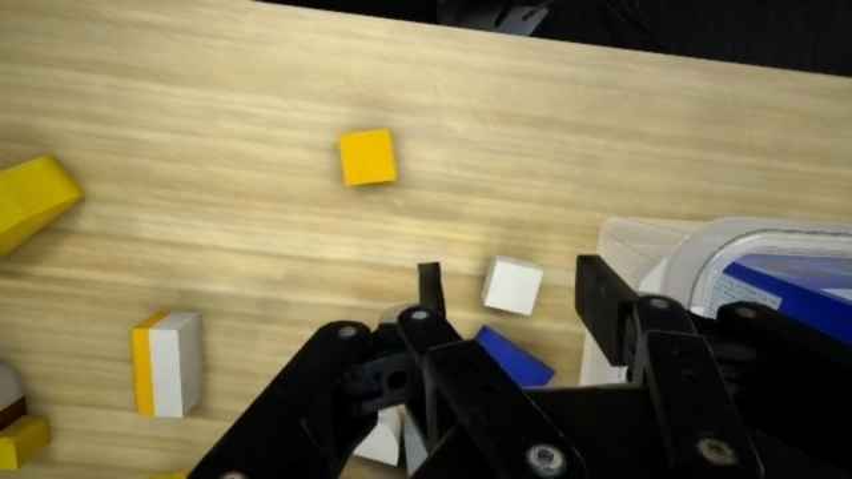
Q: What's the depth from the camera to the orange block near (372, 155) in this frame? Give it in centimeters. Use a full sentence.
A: From the viewpoint of this photo, the orange block near (372, 155) is 29.9cm away.
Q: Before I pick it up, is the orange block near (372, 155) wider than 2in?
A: No
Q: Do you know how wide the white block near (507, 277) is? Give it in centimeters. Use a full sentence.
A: The real width of the white block near (507, 277) is roughly 3.6cm.
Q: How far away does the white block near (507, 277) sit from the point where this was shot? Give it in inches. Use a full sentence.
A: The white block near (507, 277) has a depth from the camera of 12.5in.
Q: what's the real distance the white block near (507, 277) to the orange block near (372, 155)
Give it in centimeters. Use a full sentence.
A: The distance of the white block near (507, 277) from the orange block near (372, 155) is about 11.9cm.
